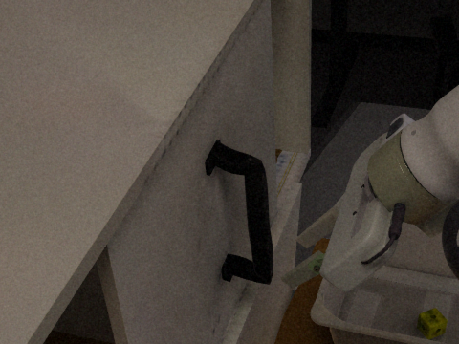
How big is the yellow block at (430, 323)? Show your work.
Physical size ≈ 4.8 cm
Opposite edges: (418, 329), (445, 318)
Size in the image = √((445 - 418)² + (329 - 318)²) = 29 px
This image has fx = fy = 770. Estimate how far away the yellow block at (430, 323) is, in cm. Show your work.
Distance from the camera = focal length · physical size / size in the image = 770 · 4.8 / 29 = 127.4 cm
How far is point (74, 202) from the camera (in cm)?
64.0
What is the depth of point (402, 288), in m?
1.382
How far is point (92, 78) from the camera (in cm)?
79.0
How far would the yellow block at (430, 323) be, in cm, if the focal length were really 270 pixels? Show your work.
Distance from the camera = focal length · physical size / size in the image = 270 · 4.8 / 29 = 44.7 cm
